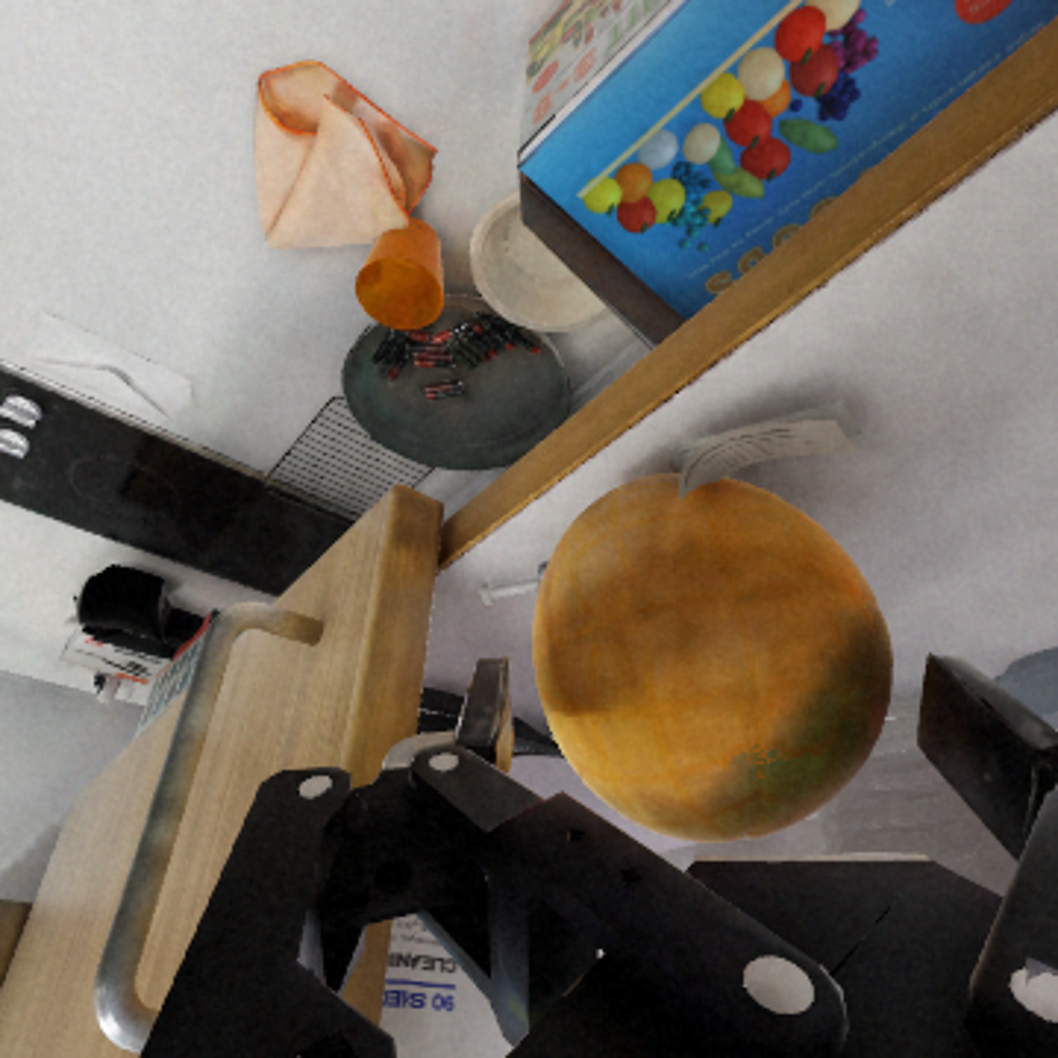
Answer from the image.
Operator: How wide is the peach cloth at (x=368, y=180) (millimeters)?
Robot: Approximately 155 millimetres
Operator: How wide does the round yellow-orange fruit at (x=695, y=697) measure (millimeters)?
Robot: Approximately 73 millimetres
